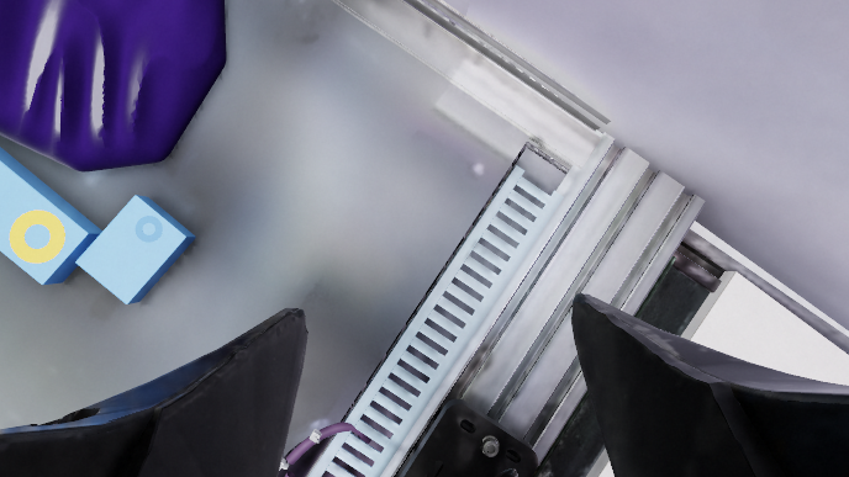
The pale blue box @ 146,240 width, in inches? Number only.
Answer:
2
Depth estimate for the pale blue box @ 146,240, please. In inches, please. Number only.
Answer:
11
